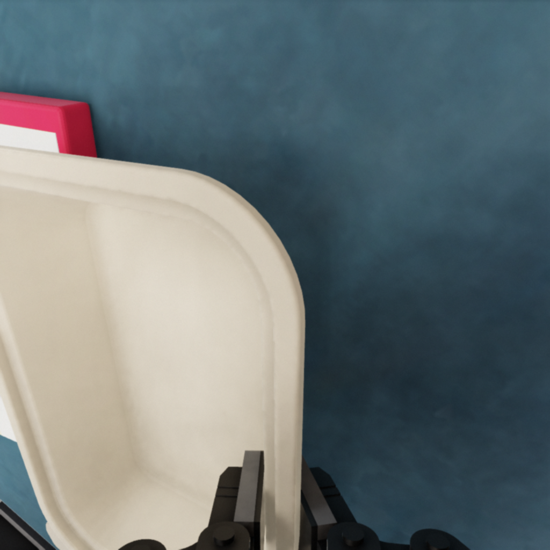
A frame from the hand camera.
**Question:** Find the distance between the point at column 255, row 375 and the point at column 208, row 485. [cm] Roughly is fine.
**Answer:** 8 centimetres

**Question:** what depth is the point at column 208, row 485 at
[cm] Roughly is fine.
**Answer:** 21 centimetres

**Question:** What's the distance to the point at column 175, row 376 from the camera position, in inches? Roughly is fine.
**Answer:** 7 inches

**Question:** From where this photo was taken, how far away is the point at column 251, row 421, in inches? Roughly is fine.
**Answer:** 7 inches

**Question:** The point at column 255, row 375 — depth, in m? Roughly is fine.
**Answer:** 0.16 metres

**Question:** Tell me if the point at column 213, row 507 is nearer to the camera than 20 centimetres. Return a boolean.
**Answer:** true

